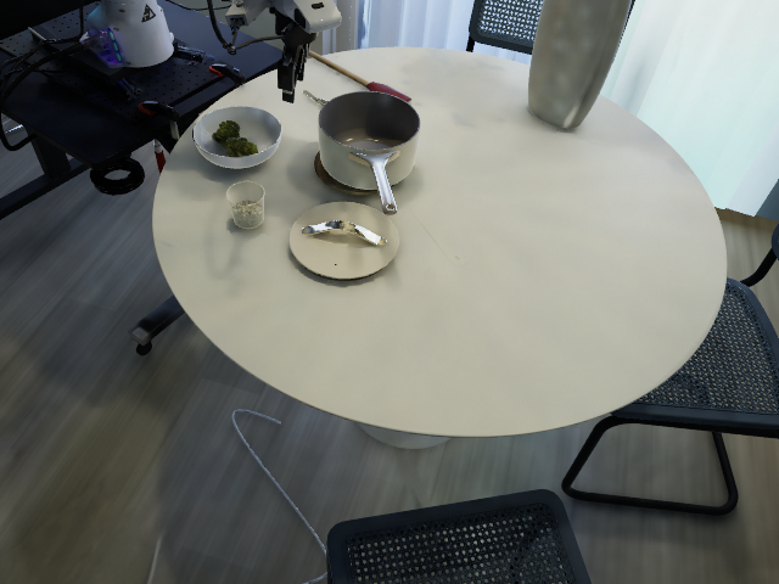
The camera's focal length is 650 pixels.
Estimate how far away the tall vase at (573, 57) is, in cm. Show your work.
True span: about 17.6 cm
Edges: (533, 48), (611, 67)
Span in pixels = sqrt((611 - 533)^2 + (67 - 48)^2) = 80 px
Depth = focal length * true span / span in pixels = 650 * 17.6 / 80 = 143.0 cm
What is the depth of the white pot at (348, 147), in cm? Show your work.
True span: about 20.2 cm
Edges: (317, 129), (414, 164)
Span in pixels = sqrt((414 - 317)^2 + (164 - 129)^2) = 103 px
Depth = focal length * true span / span in pixels = 650 * 20.2 / 103 = 127.5 cm
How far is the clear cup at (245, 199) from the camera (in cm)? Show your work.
True span: about 8.8 cm
Edges: (245, 181), (245, 228)
Span in pixels = 228 - 181 = 47 px
Depth = focal length * true span / span in pixels = 650 * 8.8 / 47 = 121.7 cm
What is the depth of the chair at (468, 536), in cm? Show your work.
True span: about 44.8 cm
Edges: (327, 536), (574, 536)
Span in pixels = 574 - 327 = 247 px
Depth = focal length * true span / span in pixels = 650 * 44.8 / 247 = 117.9 cm
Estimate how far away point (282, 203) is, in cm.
127.3
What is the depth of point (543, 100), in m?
1.470
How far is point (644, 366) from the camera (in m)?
1.067
